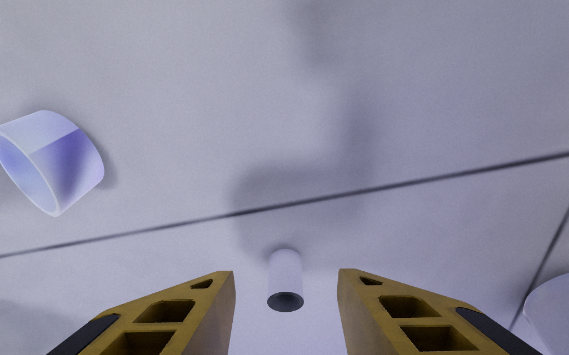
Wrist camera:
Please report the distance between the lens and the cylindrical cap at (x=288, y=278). 11.9 cm
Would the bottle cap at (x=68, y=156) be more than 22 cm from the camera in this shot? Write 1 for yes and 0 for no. 0
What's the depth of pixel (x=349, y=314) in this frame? 8.1 cm
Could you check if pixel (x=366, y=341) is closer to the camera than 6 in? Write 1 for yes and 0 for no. 1
